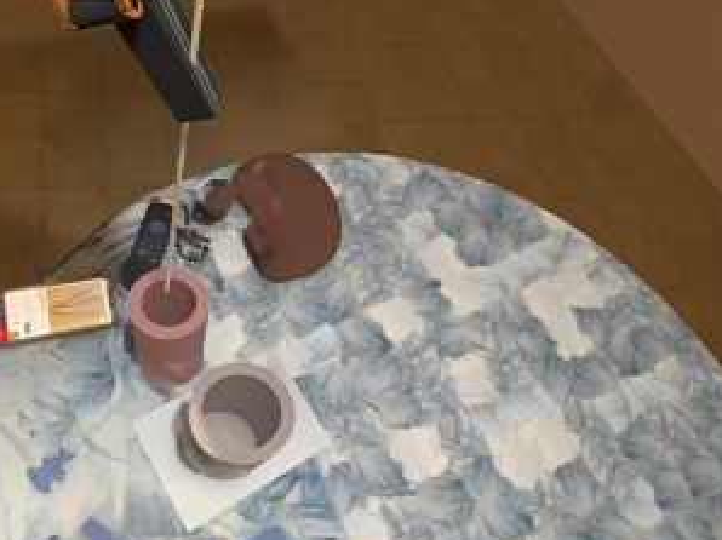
teleop here, will the grey hollow cylinder at <238, 398> fit between the pads at 20 cm open? Answer: yep
How far back from the lens is the grey hollow cylinder at <238, 398>? Measure in cm. Answer: 58.9 cm
what depth is the smartphone at <20, 316> at
Measure in cm. Answer: 64.6 cm
